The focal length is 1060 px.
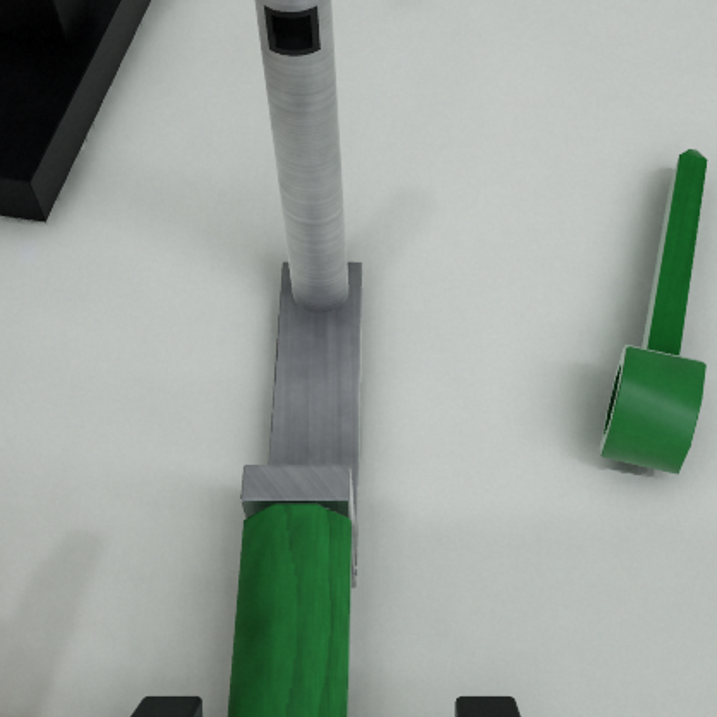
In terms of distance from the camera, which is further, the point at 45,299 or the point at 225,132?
the point at 225,132

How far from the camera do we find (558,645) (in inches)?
6.88

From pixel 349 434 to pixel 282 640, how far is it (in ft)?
0.184

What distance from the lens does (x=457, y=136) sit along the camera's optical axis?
244mm

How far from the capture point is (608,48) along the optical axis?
0.260 meters

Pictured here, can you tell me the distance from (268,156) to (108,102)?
0.137ft

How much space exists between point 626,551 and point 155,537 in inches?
3.29

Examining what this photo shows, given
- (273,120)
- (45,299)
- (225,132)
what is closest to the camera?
(273,120)

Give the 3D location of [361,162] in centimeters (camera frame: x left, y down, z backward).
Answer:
(-0.1, -4.4, -24.1)

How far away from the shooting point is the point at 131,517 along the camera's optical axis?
0.627ft

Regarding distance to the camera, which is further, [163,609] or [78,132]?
[78,132]

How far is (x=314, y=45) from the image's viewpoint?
158 mm

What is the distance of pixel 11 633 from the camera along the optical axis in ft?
0.588

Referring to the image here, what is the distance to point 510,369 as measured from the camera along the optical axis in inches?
8.16

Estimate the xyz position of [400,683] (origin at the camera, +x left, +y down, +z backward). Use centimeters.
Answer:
(-0.7, 5.3, -17.2)

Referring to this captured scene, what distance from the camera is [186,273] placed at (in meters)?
0.223

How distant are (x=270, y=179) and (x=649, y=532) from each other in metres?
0.113
